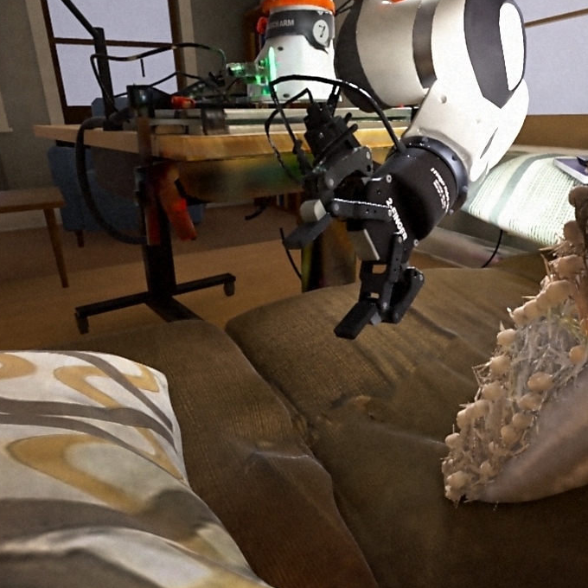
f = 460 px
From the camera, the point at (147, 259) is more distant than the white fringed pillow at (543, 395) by 1481 millimeters.
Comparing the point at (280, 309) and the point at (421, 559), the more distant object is the point at (280, 309).
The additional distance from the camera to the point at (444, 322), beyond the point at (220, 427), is 205 millimeters.
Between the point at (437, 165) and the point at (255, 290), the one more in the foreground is the point at (437, 165).
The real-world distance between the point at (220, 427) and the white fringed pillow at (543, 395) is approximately 280 millimeters.
